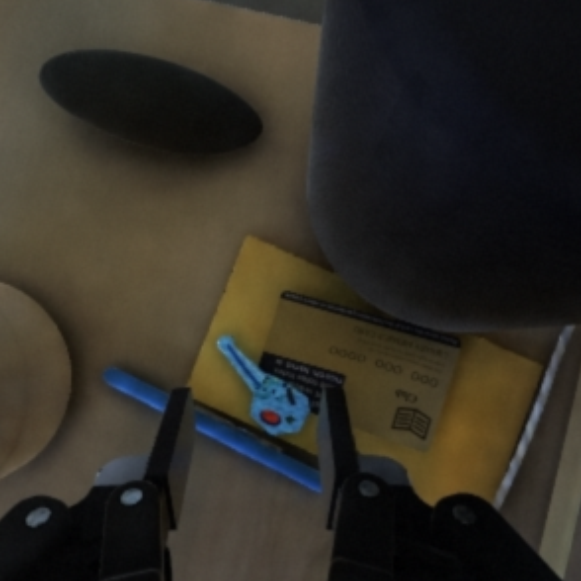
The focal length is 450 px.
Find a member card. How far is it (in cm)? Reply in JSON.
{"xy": [380, 364], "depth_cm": 20.7}
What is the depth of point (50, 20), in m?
0.224
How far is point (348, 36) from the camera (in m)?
0.080
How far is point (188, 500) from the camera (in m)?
0.211
